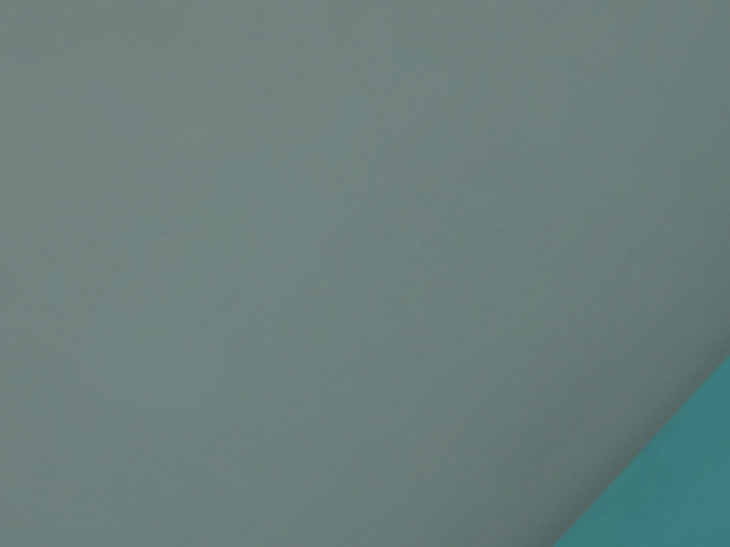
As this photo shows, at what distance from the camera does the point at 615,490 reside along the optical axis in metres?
0.635

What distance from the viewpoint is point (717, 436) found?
2.016ft

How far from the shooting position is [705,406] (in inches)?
25.11

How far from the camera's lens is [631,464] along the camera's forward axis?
645 mm

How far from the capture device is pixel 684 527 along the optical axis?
0.586 meters

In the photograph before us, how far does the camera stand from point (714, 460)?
0.603 m
